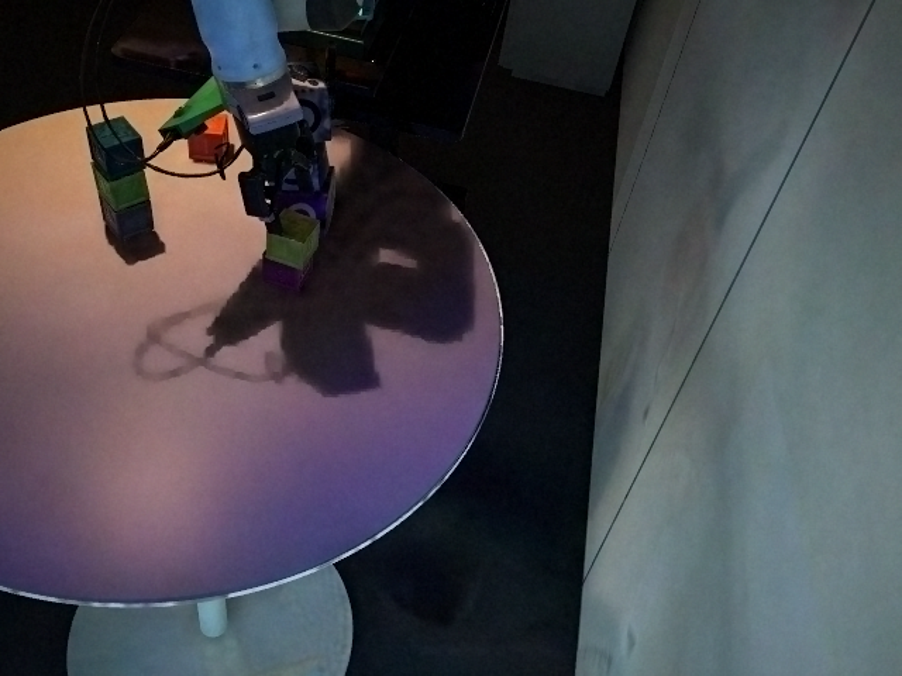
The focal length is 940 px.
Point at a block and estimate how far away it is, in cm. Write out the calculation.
Position in the image: (299, 230)
Endpoints: (283, 264), (300, 214)
Size in the image = sqrt((300 - 283)^2 + (264 - 214)^2) = 53 px
Real size: about 7.2 cm
Distance = focal length * real size / size in the image = 940 * 7.2 / 53 = 127.7 cm
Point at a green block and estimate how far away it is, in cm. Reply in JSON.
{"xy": [116, 197], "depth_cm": 129.0}
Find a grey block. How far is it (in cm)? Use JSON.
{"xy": [137, 226], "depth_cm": 134.4}
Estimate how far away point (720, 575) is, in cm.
127.6
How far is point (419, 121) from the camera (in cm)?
167.9
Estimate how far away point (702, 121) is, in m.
2.057
